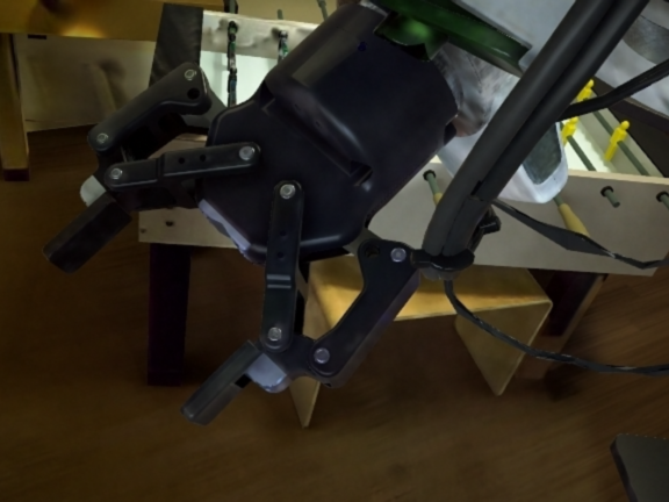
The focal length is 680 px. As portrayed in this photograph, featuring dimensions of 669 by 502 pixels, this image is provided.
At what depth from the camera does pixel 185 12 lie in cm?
185.6

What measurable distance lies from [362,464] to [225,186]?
67.64 inches

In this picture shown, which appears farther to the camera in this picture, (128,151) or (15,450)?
(15,450)

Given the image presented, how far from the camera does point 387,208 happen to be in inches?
62.26

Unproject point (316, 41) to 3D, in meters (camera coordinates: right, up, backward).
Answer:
(-0.007, 0.083, -0.269)

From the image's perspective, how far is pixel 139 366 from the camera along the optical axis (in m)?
1.972

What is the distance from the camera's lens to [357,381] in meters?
2.092

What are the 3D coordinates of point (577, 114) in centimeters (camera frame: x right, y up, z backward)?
(7.3, 4.1, -20.8)

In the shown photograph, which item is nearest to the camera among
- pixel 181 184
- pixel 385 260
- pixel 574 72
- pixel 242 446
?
pixel 574 72

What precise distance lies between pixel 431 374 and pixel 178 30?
1276 mm

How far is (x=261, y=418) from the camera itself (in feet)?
6.300

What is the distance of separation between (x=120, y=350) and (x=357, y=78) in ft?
6.227

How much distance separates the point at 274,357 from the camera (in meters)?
0.252

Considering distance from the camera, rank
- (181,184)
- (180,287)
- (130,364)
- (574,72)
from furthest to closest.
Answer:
(130,364), (180,287), (181,184), (574,72)

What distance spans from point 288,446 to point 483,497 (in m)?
0.550

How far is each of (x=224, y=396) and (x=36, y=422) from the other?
1.736 meters

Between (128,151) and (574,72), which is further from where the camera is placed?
(128,151)

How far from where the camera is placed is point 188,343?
207.4cm

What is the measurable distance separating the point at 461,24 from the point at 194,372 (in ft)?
6.243

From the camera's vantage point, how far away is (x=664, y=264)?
6.03 inches

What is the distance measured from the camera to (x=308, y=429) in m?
1.925

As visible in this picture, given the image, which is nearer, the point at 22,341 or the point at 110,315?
the point at 22,341

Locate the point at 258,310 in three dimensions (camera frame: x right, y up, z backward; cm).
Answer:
(-25.2, -19.8, -223.6)
